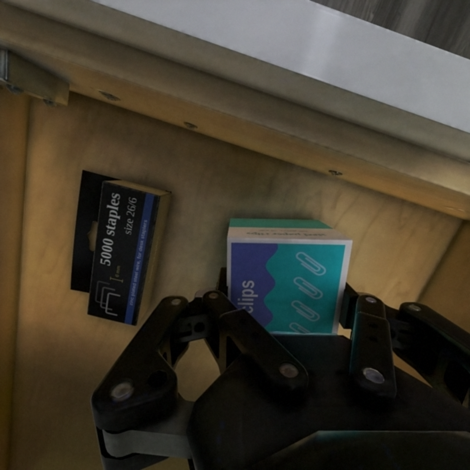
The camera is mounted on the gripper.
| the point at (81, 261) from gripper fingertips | 16.7 cm |
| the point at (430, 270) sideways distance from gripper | 14.2 cm right |
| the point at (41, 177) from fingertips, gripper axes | 18.9 cm left; 7.2 cm up; 3.0 cm forward |
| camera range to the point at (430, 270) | 19.6 cm |
